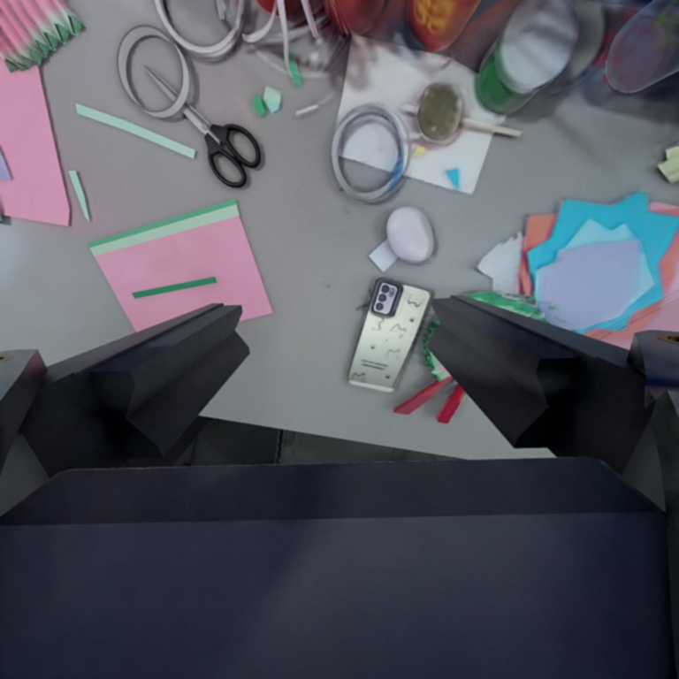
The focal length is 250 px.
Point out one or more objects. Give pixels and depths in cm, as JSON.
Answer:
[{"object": "sky blue paper sheet", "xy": [591, 235], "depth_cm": 29.9}, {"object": "black handled scissors", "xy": [216, 136], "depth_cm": 27.8}, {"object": "pink paper sheet", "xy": [142, 262], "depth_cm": 33.2}, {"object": "lilac paper sheet", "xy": [598, 290], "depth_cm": 31.8}, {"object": "white paper sheet", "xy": [399, 68], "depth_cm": 25.8}, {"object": "small dish", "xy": [437, 105], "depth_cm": 25.4}]

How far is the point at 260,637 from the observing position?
1.3cm

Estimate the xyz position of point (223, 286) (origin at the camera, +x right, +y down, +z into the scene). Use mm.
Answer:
(-161, -73, 340)

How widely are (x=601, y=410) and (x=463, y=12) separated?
0.342m

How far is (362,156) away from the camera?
28.5 centimetres

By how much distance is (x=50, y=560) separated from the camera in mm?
16

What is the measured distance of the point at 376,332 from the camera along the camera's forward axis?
13.69 inches

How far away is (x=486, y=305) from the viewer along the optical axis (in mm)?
79

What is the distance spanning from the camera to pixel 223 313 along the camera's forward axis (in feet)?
0.278

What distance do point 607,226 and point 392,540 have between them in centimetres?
45.3

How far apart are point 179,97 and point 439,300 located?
1.191 ft

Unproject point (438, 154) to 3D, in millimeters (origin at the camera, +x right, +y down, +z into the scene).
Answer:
(114, -213, 282)

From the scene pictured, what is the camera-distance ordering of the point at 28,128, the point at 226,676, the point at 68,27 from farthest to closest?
the point at 28,128
the point at 68,27
the point at 226,676

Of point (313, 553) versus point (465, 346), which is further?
point (465, 346)

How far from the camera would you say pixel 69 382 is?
1.66 inches

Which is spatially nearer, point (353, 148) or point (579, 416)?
point (579, 416)

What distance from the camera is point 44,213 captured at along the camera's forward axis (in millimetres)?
315

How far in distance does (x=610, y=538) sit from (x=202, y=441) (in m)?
1.011
